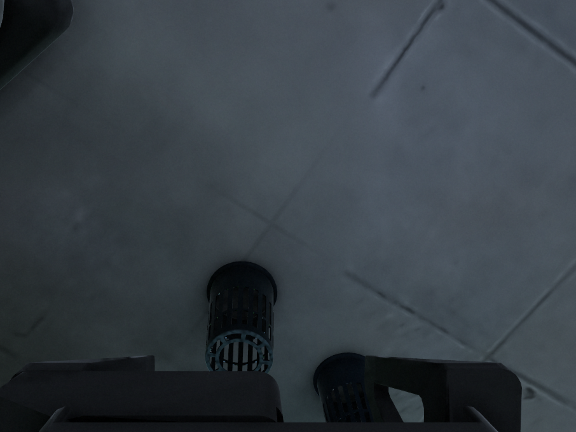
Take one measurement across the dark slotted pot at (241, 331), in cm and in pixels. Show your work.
True size ≈ 6.4 cm
Opposite edges: (208, 315), (273, 318)
Apparent size = √((273 − 208)² + (318 − 315)²) = 65 px
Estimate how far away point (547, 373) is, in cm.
55.8
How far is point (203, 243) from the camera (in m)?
0.50
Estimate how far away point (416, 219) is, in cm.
49.2
